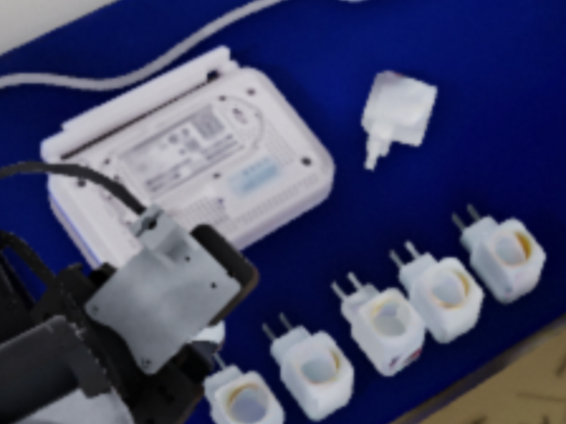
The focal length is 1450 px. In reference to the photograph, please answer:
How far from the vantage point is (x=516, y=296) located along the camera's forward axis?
1022 millimetres

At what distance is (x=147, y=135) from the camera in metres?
1.036

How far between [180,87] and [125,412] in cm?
50.0

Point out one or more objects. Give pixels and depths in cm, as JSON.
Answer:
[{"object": "white plug adapter", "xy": [501, 263], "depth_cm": 99.4}]

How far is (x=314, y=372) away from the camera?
3.192 feet

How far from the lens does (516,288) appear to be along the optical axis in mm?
1009

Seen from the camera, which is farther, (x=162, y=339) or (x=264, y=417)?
(x=264, y=417)

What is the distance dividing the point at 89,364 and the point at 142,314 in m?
0.143

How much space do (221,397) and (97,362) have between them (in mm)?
325

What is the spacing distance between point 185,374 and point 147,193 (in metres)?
0.243

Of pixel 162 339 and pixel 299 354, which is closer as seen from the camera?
pixel 162 339

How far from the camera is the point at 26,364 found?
2.048 ft

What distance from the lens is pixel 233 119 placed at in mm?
1046

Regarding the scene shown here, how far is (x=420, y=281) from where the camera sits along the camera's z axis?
98.5 cm

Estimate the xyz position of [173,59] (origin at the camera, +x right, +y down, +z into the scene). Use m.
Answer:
(-0.084, -0.117, 1.111)

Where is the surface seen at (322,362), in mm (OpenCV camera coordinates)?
(26, 101, 977)

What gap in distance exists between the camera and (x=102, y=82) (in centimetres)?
108.8
